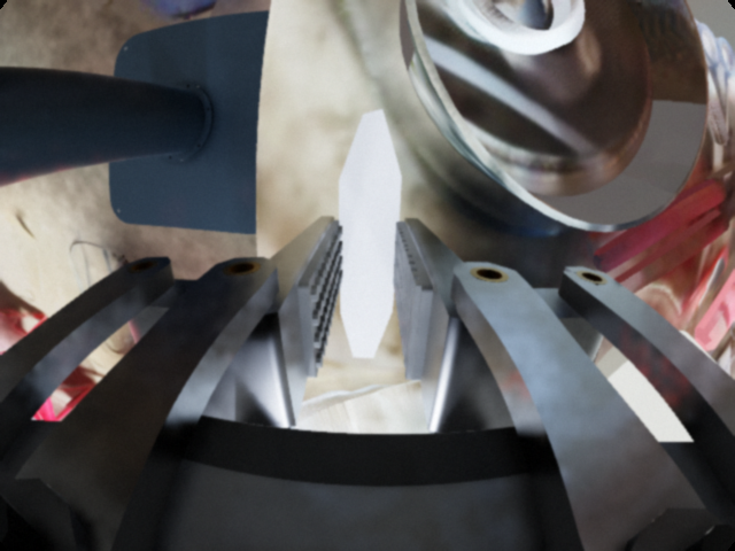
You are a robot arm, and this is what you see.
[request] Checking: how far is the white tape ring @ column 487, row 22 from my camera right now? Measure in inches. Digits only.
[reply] 2.6
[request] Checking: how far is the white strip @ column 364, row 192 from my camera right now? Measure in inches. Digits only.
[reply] 3.9
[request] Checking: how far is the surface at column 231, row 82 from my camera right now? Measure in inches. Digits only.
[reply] 21.7
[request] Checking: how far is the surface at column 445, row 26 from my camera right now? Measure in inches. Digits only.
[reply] 3.3
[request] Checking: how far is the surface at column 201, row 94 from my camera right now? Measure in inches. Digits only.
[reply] 21.6
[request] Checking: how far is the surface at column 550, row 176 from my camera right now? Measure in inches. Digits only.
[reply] 4.2
